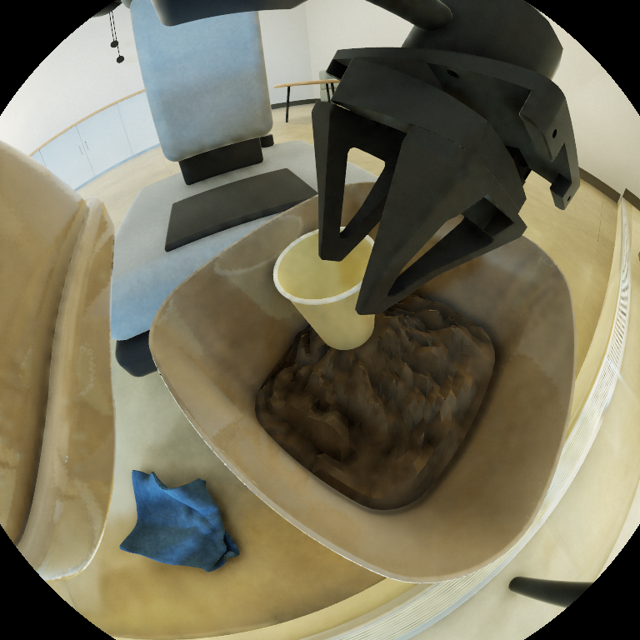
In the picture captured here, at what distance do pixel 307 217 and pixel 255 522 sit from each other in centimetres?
32.7

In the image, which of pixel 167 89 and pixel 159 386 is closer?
pixel 167 89

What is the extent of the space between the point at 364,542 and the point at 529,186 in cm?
149.0

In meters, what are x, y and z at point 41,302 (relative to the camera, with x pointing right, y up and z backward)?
(-0.078, 0.005, -0.043)

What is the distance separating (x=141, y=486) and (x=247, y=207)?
39.4cm

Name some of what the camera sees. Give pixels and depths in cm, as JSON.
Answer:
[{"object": "blue cloth", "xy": [162, 522], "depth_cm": 21.5}, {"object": "dark brown lumpy mound", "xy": [443, 361], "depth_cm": 17.9}]

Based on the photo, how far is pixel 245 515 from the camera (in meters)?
0.244

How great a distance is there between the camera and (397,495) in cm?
13.6

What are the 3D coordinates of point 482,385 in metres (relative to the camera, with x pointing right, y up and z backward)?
(0.121, -0.049, -0.166)

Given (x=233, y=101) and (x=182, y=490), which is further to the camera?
(x=233, y=101)

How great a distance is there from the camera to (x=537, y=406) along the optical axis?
91 mm

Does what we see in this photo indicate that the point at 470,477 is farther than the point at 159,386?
No

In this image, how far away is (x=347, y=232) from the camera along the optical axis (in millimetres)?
130

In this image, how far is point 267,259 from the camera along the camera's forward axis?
0.172 m

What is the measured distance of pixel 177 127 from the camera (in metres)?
0.246

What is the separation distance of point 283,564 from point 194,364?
26.6cm

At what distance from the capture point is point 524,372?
0.124m

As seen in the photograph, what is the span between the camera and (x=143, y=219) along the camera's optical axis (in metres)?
0.336
